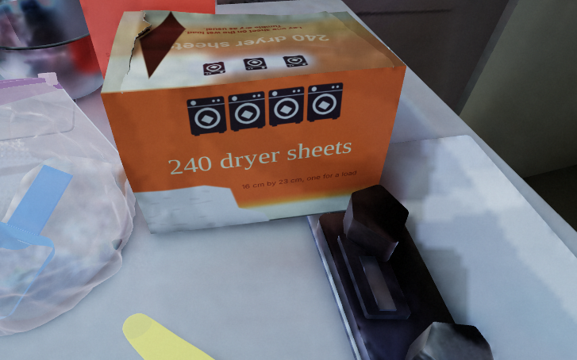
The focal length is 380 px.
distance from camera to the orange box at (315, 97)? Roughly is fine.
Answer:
22 cm.
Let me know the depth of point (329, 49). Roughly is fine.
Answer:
23 cm.
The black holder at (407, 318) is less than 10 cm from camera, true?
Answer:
No.
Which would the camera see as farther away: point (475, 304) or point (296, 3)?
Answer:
Point (296, 3).
